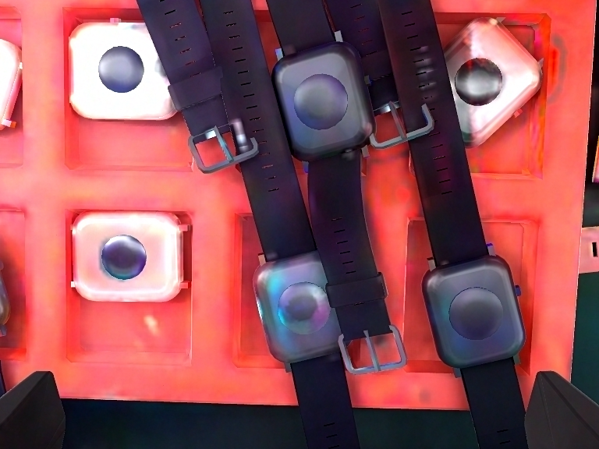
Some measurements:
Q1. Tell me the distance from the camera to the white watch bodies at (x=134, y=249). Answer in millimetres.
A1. roughly 279 mm

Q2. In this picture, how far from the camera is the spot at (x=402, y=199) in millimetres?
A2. roughly 272 mm

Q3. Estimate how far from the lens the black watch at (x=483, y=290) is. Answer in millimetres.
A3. roughly 269 mm

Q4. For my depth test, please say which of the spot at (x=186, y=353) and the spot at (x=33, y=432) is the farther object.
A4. the spot at (x=186, y=353)

